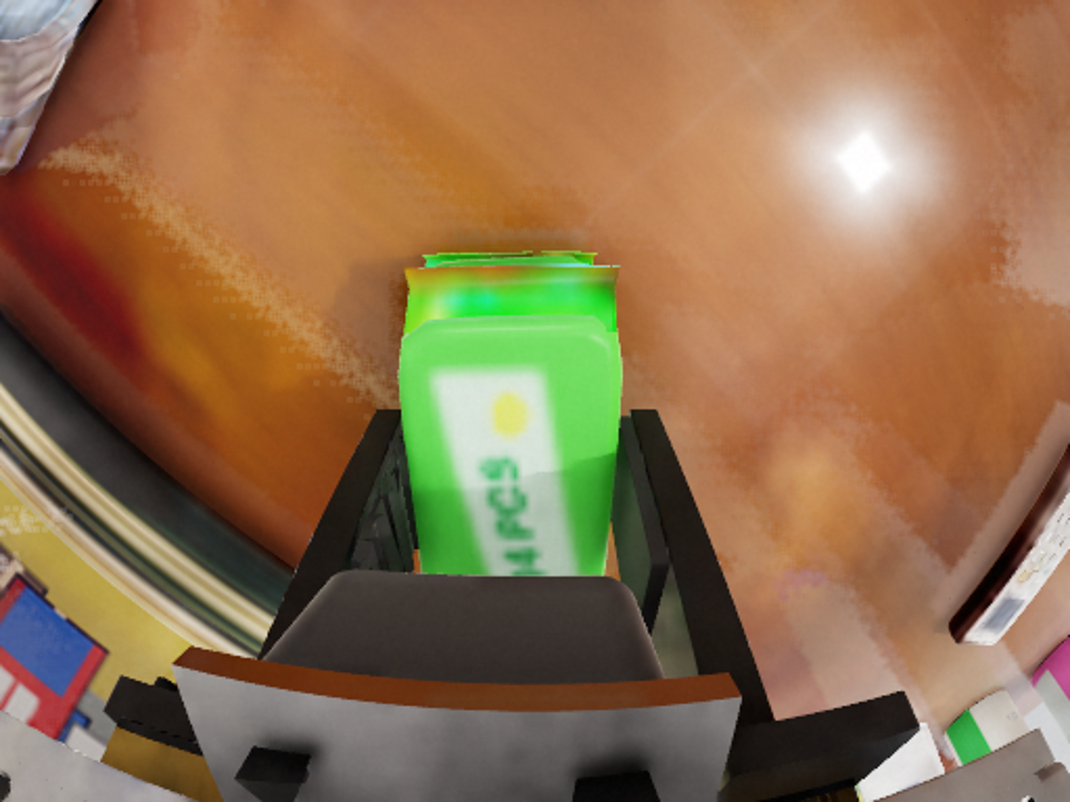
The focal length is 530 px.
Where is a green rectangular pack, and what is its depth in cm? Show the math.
Pixel: (473, 416)
Edge pixels: (401, 420), (618, 420)
Size in pixels = 618 - 401 = 217 px
Real size ~ 4.4 cm
Distance = focal length * real size / size in pixels = 530 * 4.4 / 217 = 10.7 cm
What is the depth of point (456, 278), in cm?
10.7
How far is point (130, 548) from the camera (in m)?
0.149
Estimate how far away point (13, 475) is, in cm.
12.9
